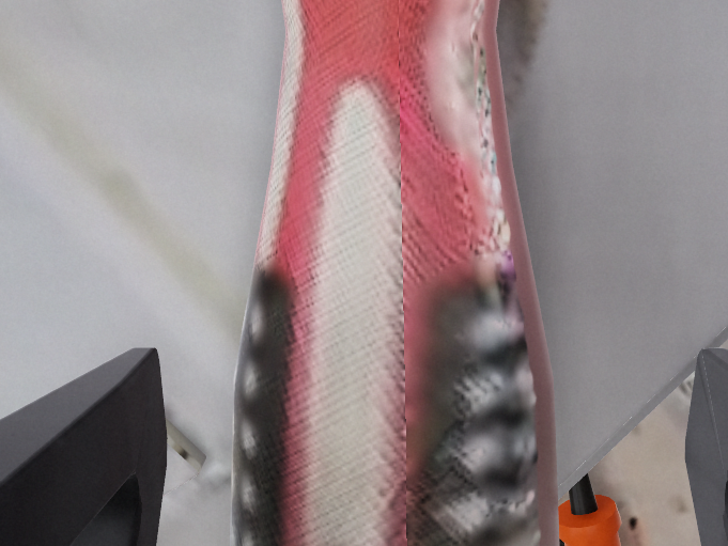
Q1. What's the z-distance of the surface at (709,275) from the camera in centimetres?
A1. 16.0 centimeters.

Q2. How far back from the lens is the surface at (600,165) in centimetres?
A2. 15.7 centimeters.

Q3. Identify whichever of the surface at (677,87) and the surface at (323,4) lies farther from the camera.
A3. The surface at (677,87).

